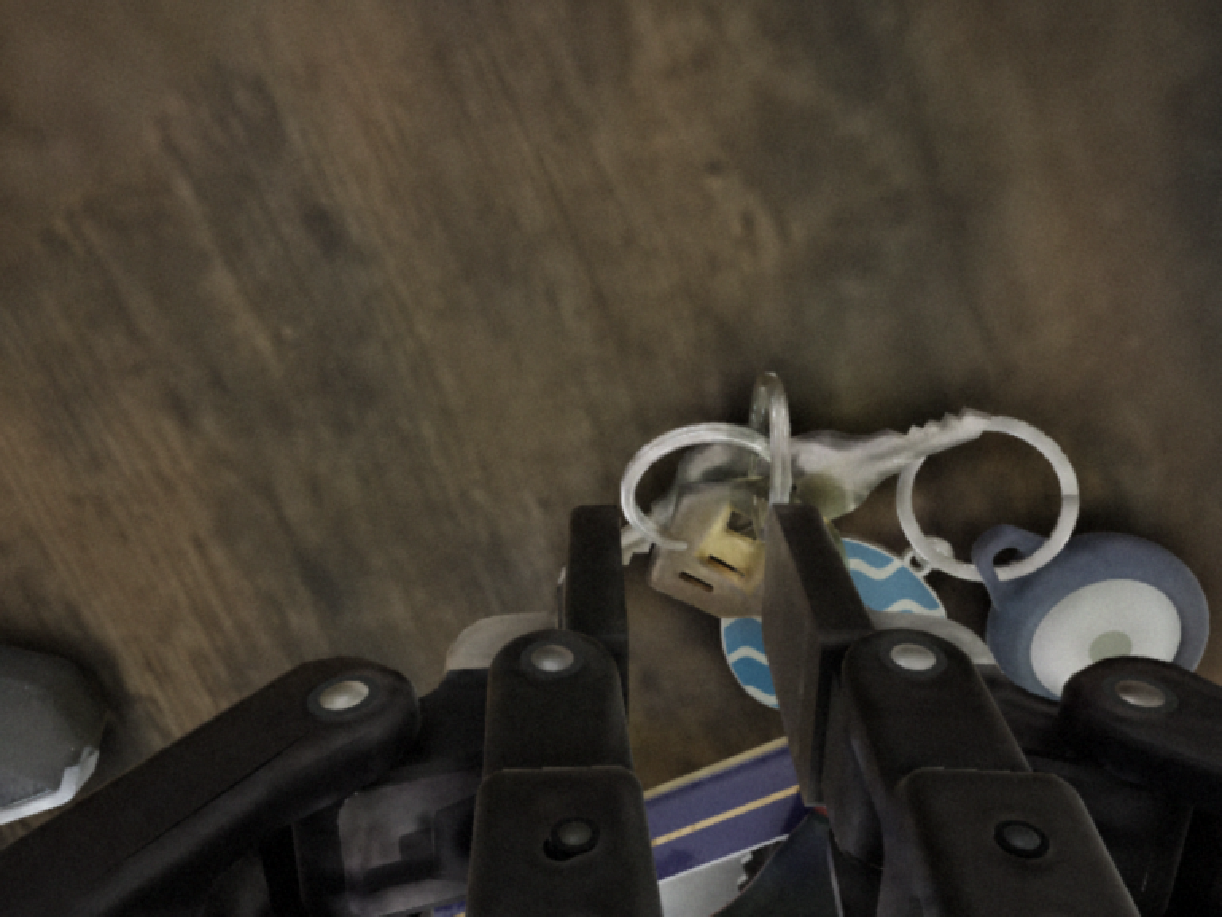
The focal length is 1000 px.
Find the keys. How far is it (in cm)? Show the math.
Location: (745, 486)
Edges: (751, 400), (847, 557)
Span in pixels = sqrt((847 - 751)^2 + (557 - 400)^2) = 184 px
Actual span: about 3.2 cm
Depth = focal length * actual span / span in pixels = 1000 * 3.2 / 184 = 17.4 cm
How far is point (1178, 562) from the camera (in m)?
0.173
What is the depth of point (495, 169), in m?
0.168
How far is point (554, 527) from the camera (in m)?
0.191
